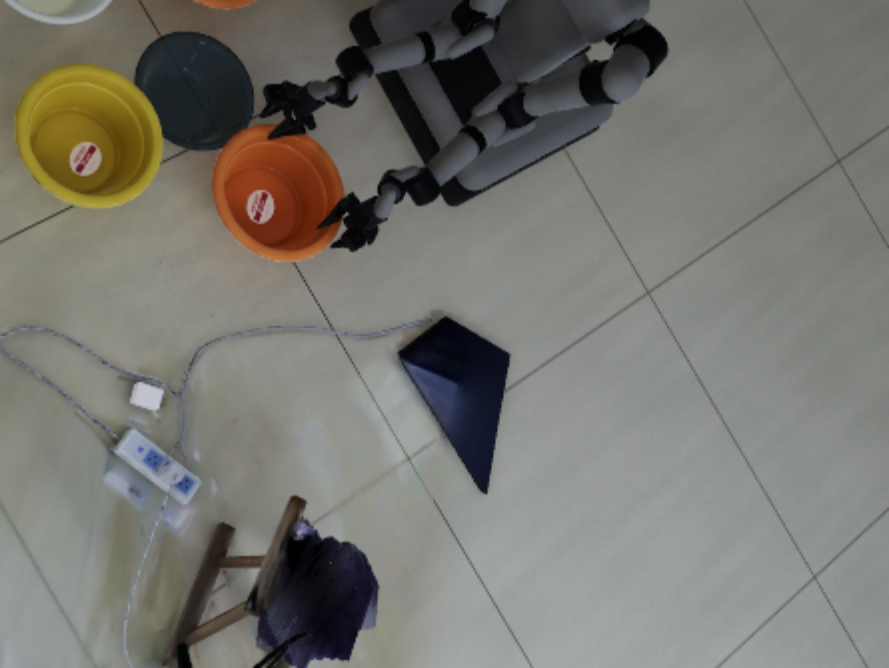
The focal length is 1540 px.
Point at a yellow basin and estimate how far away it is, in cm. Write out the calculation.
Pixel: (94, 121)
Endpoints: (13, 136), (161, 136)
Apparent size = 161 - 13 = 148 px
True size: about 29.8 cm
Depth = focal length * true size / apparent size = 1540 * 29.8 / 148 = 310.1 cm
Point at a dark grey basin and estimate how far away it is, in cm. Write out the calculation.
Pixel: (194, 115)
Endpoints: (168, 34), (225, 143)
Apparent size = sqrt((225 - 168)^2 + (143 - 34)^2) = 123 px
True size: about 25.8 cm
Depth = focal length * true size / apparent size = 1540 * 25.8 / 123 = 323.0 cm
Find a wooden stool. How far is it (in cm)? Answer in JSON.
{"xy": [192, 635], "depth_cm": 295.2}
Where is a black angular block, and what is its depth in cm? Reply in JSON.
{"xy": [460, 383], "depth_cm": 341.4}
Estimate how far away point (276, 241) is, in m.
3.315
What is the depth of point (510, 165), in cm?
342.7
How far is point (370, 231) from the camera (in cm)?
320.0
